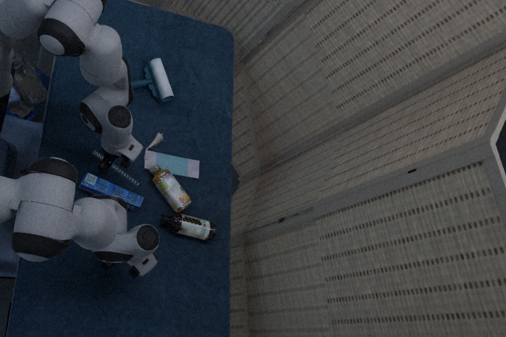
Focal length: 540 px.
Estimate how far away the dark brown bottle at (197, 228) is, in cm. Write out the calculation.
Real size ≈ 17.5 cm
Edge pixels: (167, 220), (216, 233)
Apparent size = √((216 - 167)² + (233 - 220)²) = 51 px
Distance = focal length × real size / apparent size = 540 × 17.5 / 51 = 185.3 cm
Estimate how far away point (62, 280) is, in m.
1.69
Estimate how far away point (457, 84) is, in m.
1.60
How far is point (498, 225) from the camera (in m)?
1.18
